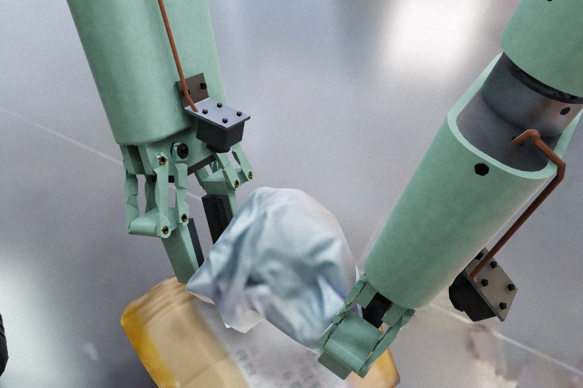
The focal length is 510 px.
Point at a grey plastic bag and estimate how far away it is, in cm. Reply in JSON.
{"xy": [298, 285], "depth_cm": 35.1}
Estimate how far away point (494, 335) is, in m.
0.53
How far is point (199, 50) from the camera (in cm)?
34.3
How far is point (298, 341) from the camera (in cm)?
34.4
